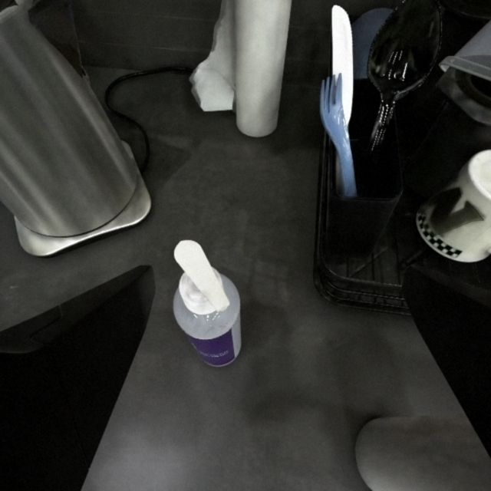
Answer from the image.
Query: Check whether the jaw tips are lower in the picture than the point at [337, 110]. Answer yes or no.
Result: Yes.
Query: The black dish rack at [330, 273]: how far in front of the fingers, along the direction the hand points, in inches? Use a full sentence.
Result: The along-axis distance from the fingertips to the black dish rack at [330, 273] works out to 5.0 inches.
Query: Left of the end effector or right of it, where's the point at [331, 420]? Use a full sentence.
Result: The point at [331, 420] is positioned to the gripper's right.
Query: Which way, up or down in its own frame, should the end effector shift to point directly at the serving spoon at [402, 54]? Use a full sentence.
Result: To aim directly at the serving spoon at [402, 54], the end effector must shift, in its own frame, up.
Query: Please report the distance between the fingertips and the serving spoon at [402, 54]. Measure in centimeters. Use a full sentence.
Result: The Euclidean distance from the gripper fingertips to the serving spoon at [402, 54] is 28.2 centimeters.
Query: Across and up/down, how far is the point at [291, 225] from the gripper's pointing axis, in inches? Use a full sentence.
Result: The alignment correction needed for the point at [291, 225] in the end effector's frame is 1.8 inches right and 3.7 inches down.
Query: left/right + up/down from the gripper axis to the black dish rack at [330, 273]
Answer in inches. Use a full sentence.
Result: To line the gripper up with the black dish rack at [330, 273] in its own frame, it should move 2.1 inches right and 2.7 inches down.
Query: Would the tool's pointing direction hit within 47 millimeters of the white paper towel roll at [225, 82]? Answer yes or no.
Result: No.
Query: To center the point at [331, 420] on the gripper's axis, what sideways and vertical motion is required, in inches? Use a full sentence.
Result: Aligning the claw with the point at [331, 420] in gripper coordinates takes 2.8 inches right and 9.0 inches down.
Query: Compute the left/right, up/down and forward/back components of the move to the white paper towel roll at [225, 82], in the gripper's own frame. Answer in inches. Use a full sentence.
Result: In the end effector's frame, the offset from the fingertips to the white paper towel roll at [225, 82] is 1.7 inches left, 3.1 inches up and 16.3 inches forward.
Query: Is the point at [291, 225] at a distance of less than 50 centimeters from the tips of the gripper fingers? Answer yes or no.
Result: Yes.
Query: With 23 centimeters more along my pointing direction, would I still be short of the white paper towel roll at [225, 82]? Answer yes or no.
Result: Yes.
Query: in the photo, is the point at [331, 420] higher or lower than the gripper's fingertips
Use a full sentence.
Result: The point at [331, 420] is lower in the photo.
